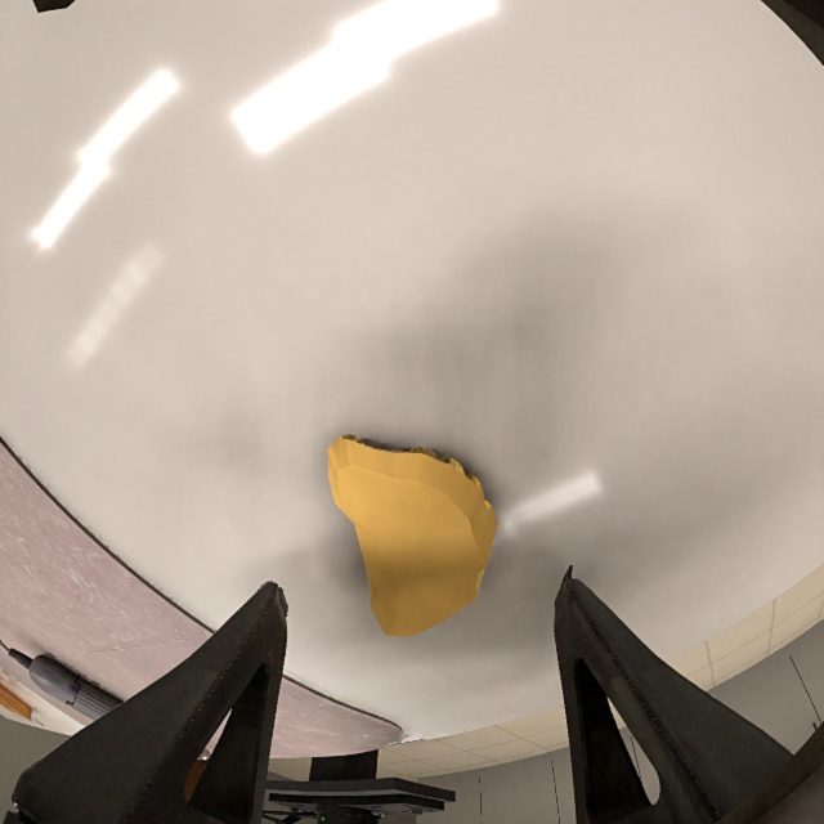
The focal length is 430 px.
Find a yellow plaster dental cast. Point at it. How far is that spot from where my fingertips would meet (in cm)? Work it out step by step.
Where the fingertips would meet: at (421, 602), depth ≈ 9.6 cm
Yellow plaster dental cast: at (392, 501), depth ≈ 9.8 cm
Ahead = object depth − fingertip depth = 9.8 − 9.6 = 0.2 cm
Right of the fingertips ≈ -0.7 cm
Down from the fingertips ≈ -2.5 cm
Straight-line distance = √(ahead² + right² + down²) = √(0.2² + (-0.7)² + (-2.5)²) = 2.6 cm
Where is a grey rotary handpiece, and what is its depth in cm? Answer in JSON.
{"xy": [53, 675], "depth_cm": 19.5}
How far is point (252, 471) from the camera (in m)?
0.11
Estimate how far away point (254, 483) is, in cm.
11.0
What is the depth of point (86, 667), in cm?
20.4
